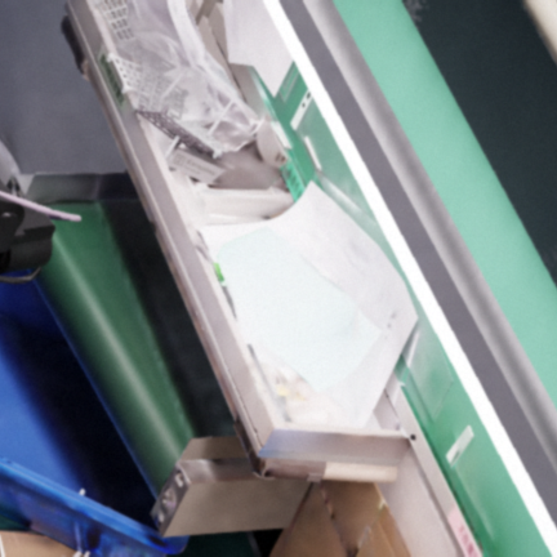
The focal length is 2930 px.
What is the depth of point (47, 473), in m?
3.342
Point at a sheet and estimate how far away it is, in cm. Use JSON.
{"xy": [286, 293], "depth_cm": 314.4}
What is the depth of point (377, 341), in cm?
308.9
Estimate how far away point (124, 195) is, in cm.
348.8
